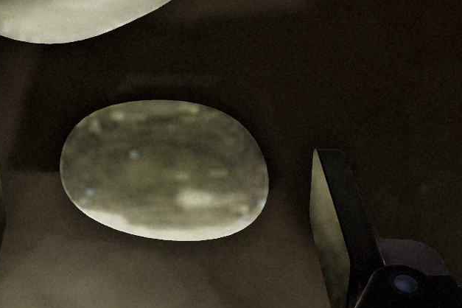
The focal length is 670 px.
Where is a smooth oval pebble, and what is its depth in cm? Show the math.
Location: (189, 174)
Endpoints: (59, 170), (267, 170)
Size in the image = 267 - 59 = 208 px
Physical size ≈ 5.3 cm
Distance from the camera = focal length × physical size / size in the image = 670 × 5.3 / 208 = 17.1 cm
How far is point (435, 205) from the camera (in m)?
0.18
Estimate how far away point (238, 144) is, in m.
0.17
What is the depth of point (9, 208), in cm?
18.1
